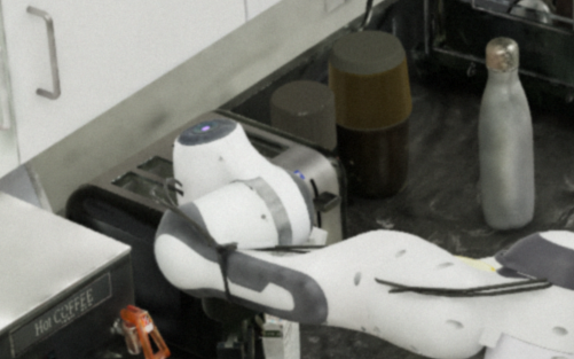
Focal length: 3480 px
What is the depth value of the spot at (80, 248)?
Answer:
approximately 3.72 m
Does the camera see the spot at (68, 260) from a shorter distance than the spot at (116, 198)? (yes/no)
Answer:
yes
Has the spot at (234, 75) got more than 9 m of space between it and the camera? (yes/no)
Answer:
no
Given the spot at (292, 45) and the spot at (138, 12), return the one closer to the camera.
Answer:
the spot at (138, 12)
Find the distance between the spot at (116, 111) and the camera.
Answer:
approximately 4.50 m
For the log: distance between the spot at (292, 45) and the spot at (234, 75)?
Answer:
approximately 0.13 m
